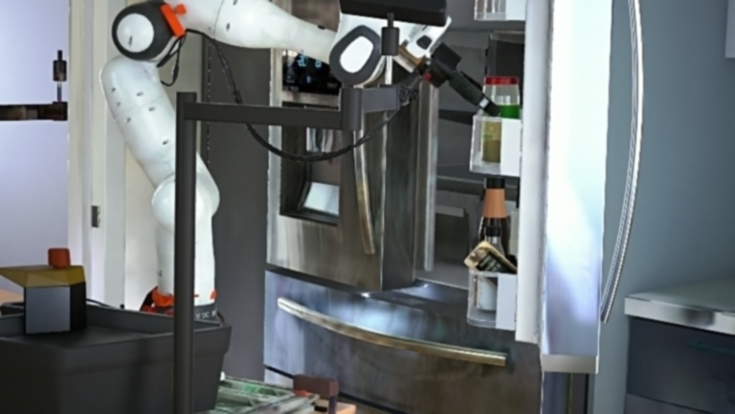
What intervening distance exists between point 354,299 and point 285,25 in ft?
2.617

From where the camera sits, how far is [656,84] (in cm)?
301.8

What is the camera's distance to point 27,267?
2566 mm

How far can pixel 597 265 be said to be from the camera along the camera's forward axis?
2474mm

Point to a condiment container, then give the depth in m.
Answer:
(490, 258), 2.565 m

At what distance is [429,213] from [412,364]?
34.7 centimetres

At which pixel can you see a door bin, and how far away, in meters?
(495,287), 2.559 meters

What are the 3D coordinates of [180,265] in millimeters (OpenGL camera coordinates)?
(-301, -95, -2313)

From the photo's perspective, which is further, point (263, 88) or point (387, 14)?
point (263, 88)

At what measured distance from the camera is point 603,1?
95.31 inches

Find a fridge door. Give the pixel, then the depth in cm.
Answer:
[583, 94], 244.3 cm

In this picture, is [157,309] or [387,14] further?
[157,309]

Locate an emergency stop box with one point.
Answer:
[59,291]

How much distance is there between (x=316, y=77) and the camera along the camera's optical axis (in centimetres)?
334.0

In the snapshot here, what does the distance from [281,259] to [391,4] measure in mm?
1325

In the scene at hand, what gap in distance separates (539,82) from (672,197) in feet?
2.418

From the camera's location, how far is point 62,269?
8.438 ft

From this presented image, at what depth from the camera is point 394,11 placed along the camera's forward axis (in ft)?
7.502

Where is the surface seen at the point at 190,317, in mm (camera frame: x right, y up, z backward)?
(-286, -179, -2328)

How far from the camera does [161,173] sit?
2748 mm
